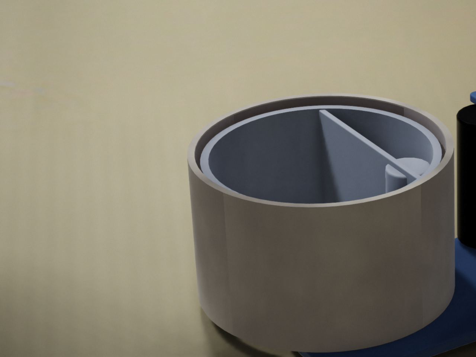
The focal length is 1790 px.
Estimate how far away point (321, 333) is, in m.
0.523
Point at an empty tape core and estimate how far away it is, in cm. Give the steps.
Location: (257, 273)
Edge pixels: (192, 224), (454, 220)
Size in the image = sqrt((454 - 192)^2 + (224 - 220)^2) = 262 px
Actual size ≈ 7.8 cm
Distance = focal length * actual size / size in the image = 1790 * 7.8 / 262 = 53.3 cm
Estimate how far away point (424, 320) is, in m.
0.535
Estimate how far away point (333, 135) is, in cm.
56.8
